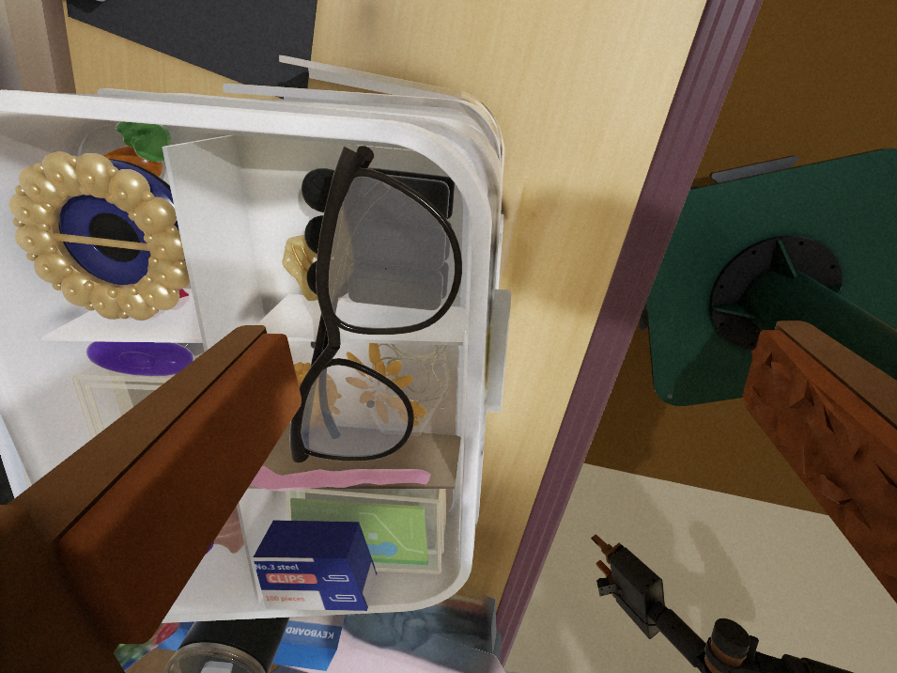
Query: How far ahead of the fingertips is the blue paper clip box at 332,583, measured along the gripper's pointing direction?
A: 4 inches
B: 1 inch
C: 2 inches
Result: A
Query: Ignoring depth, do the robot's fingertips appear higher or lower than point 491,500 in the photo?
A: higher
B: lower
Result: A
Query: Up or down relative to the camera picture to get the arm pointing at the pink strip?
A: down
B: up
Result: A
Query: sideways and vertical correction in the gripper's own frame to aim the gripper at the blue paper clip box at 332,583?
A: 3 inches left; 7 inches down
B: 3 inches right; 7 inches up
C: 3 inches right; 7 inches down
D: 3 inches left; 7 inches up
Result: A
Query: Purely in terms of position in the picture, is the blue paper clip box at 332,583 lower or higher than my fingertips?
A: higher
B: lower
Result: B
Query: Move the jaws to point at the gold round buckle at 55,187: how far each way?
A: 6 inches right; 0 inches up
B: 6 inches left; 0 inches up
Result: B
